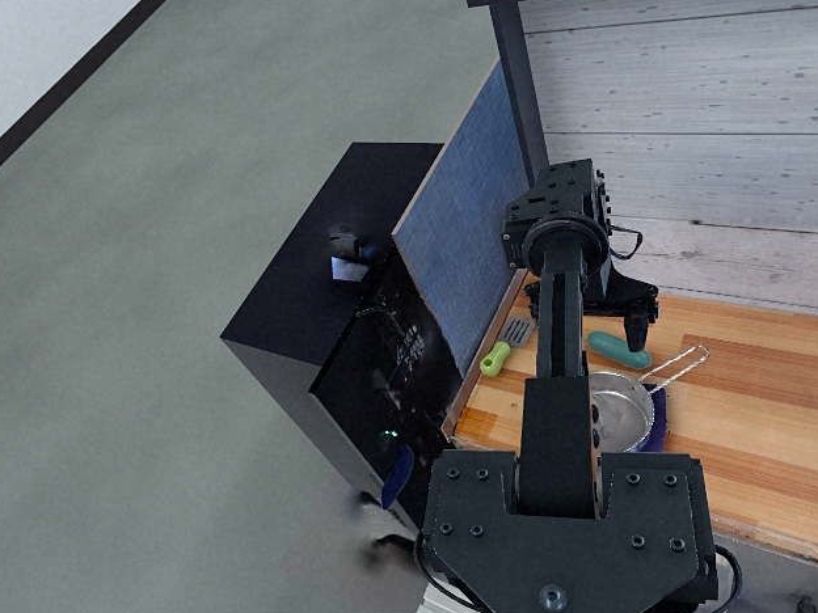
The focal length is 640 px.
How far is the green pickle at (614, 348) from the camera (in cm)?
64.0
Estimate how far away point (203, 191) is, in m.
2.308
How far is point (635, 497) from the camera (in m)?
0.231
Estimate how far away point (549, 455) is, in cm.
26.2
